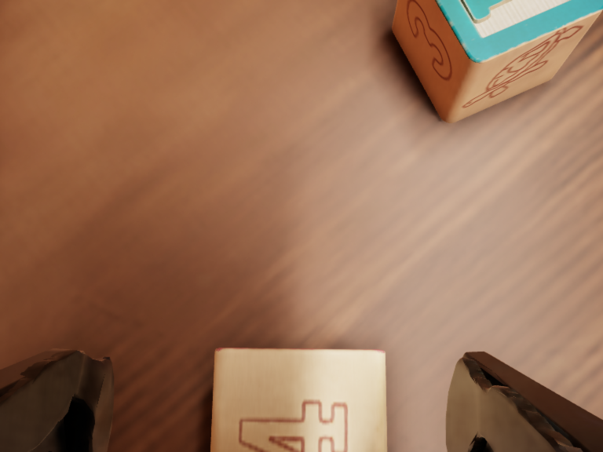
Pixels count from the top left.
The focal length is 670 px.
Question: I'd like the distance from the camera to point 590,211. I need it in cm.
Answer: about 15.1 cm

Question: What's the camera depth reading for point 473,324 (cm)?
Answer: about 14.5 cm

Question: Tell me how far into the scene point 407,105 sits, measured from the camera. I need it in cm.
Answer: about 15.9 cm

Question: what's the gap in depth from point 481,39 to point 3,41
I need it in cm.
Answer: about 3.6 cm

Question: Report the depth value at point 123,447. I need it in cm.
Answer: about 14.0 cm

